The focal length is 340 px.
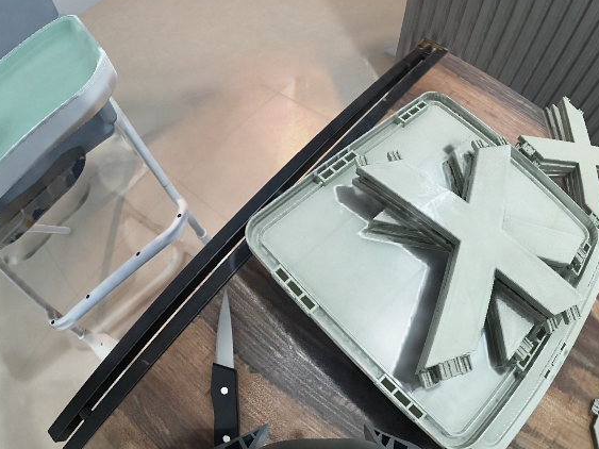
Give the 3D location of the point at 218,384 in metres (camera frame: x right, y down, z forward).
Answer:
(-0.067, 0.130, 0.250)

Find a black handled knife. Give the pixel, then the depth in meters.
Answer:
(229, 422), 0.236 meters

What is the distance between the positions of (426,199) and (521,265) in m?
0.087

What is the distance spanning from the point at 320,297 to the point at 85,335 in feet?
2.973

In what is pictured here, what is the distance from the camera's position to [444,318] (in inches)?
7.63

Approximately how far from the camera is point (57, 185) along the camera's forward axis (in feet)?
1.807

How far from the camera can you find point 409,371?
0.715 feet

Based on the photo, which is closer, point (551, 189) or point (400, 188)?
point (400, 188)

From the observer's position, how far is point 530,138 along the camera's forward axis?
0.321m

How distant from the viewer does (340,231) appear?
271mm

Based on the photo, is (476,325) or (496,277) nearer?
(476,325)

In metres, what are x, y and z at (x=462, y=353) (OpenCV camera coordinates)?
(0.100, 0.080, 0.183)

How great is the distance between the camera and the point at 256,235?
275 mm

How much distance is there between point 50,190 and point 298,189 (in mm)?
559

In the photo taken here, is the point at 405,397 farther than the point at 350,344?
No

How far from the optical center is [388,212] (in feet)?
0.837

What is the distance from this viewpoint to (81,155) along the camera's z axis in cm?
56.7

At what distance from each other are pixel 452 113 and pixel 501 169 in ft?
0.364
